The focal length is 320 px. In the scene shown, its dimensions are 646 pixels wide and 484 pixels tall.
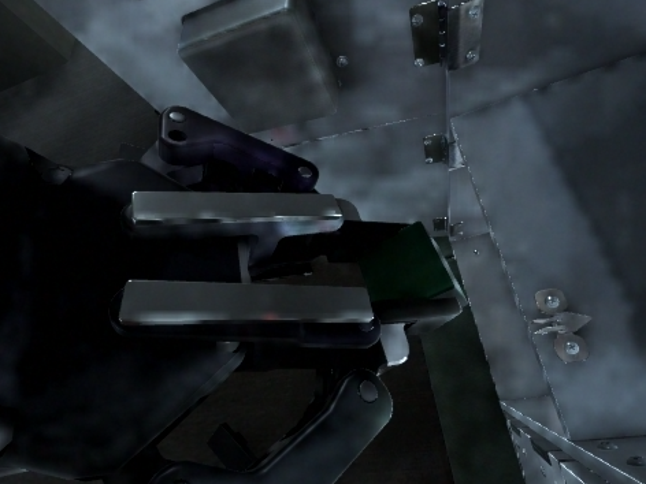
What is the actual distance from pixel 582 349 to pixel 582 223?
81 millimetres

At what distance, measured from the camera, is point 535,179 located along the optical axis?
0.229m

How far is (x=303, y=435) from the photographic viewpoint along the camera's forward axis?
0.227 ft

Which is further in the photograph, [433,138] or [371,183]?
[371,183]

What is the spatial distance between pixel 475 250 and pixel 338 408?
0.490m

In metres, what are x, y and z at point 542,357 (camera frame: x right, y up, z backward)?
(0.132, -0.069, -0.191)

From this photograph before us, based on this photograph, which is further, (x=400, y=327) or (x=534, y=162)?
(x=534, y=162)

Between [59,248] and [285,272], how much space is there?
71 millimetres

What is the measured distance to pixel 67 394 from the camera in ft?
0.203

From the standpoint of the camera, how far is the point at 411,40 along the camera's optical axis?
223 mm

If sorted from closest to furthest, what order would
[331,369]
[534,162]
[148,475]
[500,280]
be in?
1. [148,475]
2. [331,369]
3. [534,162]
4. [500,280]

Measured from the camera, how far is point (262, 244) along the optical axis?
0.342 ft

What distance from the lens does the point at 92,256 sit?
78mm

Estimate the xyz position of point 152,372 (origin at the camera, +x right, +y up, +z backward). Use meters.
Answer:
(-0.036, -0.028, -0.069)

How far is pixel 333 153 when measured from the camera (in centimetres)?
34.2

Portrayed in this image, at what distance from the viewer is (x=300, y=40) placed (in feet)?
0.639

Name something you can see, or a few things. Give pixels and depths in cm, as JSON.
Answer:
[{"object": "dark green block", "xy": [419, 267], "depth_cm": 11.5}]

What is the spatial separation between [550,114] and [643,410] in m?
0.201
